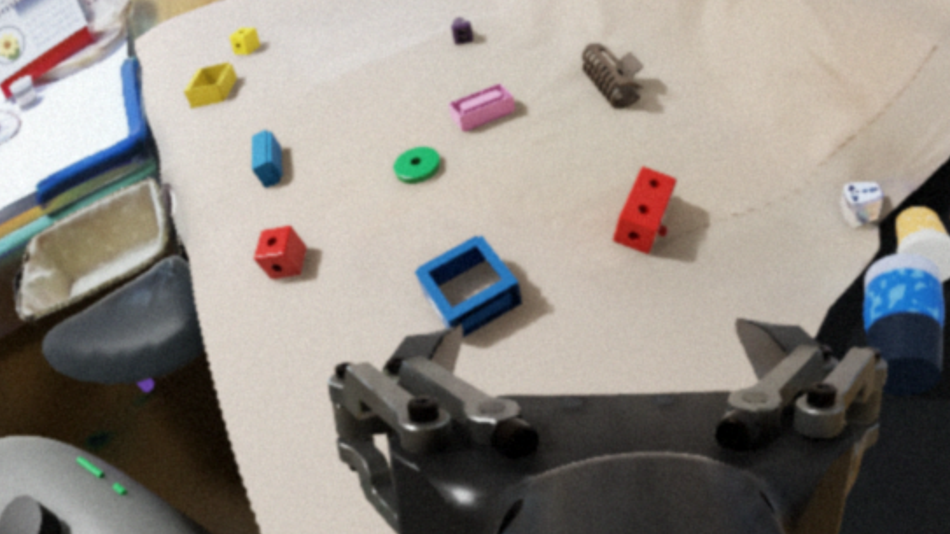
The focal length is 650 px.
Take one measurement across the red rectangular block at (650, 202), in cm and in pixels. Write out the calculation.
Physical size ≈ 7.6 cm
Endpoints: (633, 250), (662, 173)
Size in pixels = √((662 - 633)² + (250 - 173)²) = 82 px
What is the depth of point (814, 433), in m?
0.114
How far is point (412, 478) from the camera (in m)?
0.111
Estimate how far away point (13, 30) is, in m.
0.998
